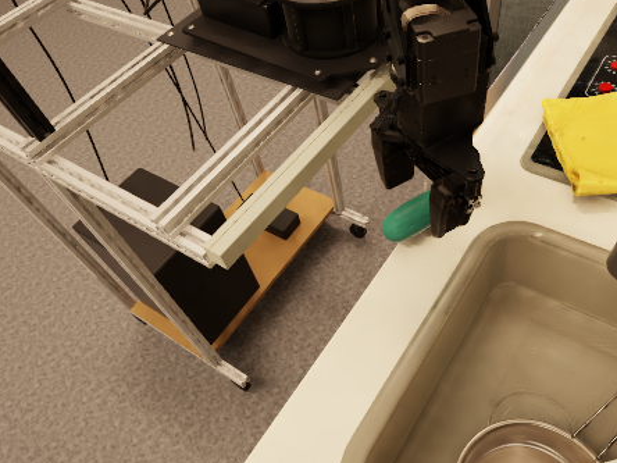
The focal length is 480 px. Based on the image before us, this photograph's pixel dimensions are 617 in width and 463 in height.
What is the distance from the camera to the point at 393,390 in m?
0.289

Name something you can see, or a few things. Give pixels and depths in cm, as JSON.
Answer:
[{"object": "green rounded cylinder", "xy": [407, 213], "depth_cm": 34.6}]

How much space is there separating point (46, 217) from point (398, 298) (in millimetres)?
707

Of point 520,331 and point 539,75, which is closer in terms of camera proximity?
point 520,331

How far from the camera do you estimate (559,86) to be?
43.7cm

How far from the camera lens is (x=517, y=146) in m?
0.401

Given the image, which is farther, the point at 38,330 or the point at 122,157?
the point at 122,157

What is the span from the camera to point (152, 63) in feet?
1.898

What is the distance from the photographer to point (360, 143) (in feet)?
4.510

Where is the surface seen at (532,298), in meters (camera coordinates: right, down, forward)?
(0.184, 0.055, 0.378)

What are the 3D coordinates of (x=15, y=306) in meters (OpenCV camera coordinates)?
(-0.701, 0.185, 1.234)

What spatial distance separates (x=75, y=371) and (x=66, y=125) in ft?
2.444

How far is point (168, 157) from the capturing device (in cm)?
147.9

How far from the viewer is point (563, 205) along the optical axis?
35.6 centimetres

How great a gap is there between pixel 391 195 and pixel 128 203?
85.6cm

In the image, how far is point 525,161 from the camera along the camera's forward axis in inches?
15.08

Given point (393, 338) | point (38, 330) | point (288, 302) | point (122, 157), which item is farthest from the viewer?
point (122, 157)

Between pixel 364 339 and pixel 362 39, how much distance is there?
31.2cm
